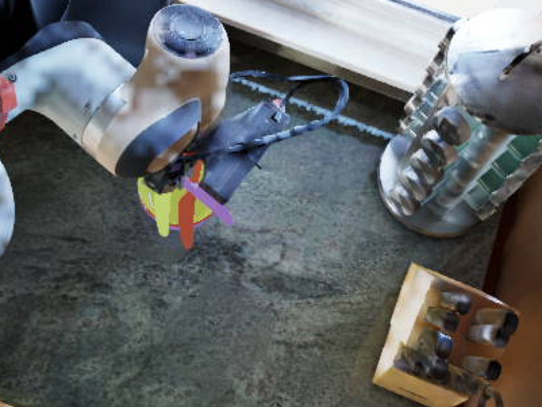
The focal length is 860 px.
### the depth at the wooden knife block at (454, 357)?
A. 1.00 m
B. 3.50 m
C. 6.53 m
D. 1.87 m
A

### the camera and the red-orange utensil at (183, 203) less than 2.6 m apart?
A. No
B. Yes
B

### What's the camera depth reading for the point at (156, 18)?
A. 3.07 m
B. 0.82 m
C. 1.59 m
B

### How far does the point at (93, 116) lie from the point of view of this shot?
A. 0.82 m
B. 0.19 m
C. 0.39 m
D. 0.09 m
A

